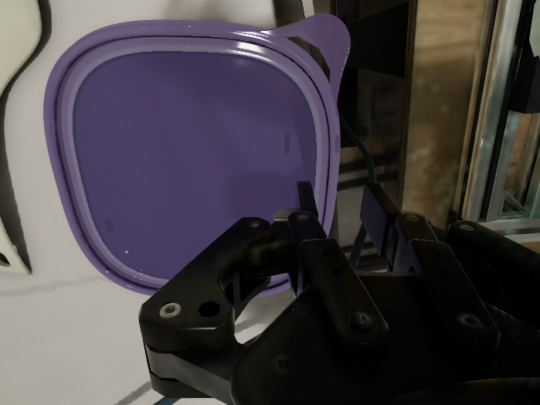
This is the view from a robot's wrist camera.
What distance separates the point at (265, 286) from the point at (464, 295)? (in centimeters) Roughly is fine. 7 centimeters
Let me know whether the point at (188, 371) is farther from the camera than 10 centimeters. no
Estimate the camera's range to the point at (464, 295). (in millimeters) 80 millimeters
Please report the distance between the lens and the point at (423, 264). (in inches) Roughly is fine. 4 inches
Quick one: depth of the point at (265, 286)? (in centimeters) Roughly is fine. 13 centimeters
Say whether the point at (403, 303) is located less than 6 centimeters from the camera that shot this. no
